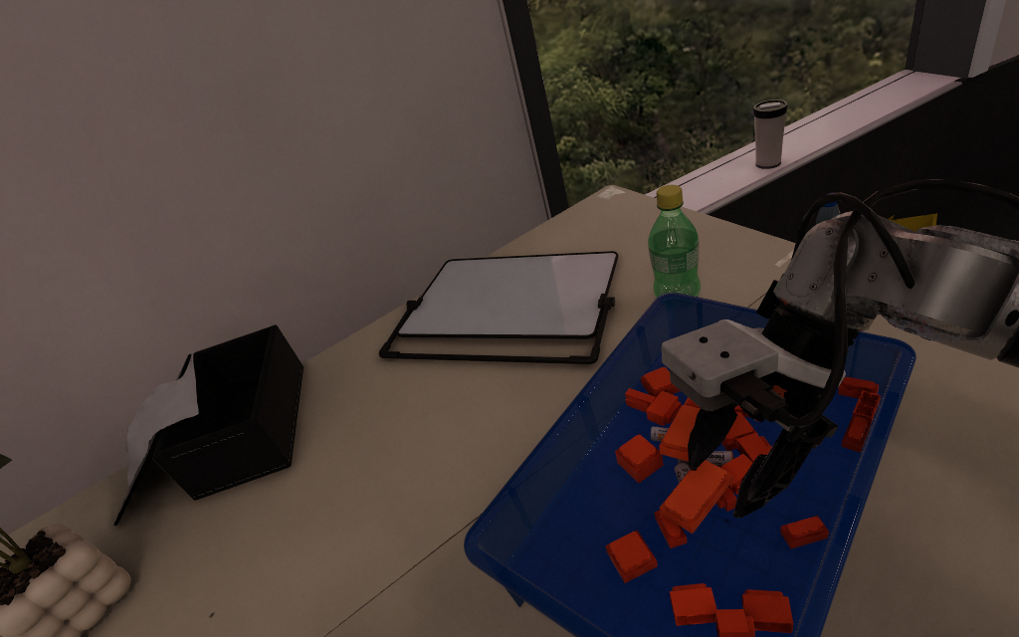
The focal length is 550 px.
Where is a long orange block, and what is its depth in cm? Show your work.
Pixel: (695, 501)
Edge pixels: (674, 522), (717, 466)
Size in the image = √((717 − 674)² + (522 − 466)²) = 71 px
Actual size ≈ 6.3 cm
Depth = focal length × actual size / size in the image = 550 × 6.3 / 71 = 48.8 cm
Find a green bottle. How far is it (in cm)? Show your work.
Pixel: (674, 256)
Edge pixels: (648, 250), (698, 248)
Size in the image = √((698 − 648)² + (250 − 248)²) = 50 px
Actual size ≈ 5.7 cm
Depth = focal length × actual size / size in the image = 550 × 5.7 / 50 = 62.7 cm
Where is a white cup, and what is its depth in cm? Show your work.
Pixel: (771, 128)
Edge pixels: (770, 99), (770, 168)
Size in the image = 168 − 99 = 69 px
Actual size ≈ 18.5 cm
Depth = focal length × actual size / size in the image = 550 × 18.5 / 69 = 147.5 cm
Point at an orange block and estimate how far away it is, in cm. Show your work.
Pixel: (688, 609)
Edge pixels: (671, 606), (715, 602)
Size in the image = √((715 − 671)² + (606 − 602)²) = 44 px
Actual size ≈ 3.2 cm
Depth = focal length × actual size / size in the image = 550 × 3.2 / 44 = 40.0 cm
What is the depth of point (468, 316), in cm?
79.8
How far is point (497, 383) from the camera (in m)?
0.685
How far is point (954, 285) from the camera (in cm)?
27.4
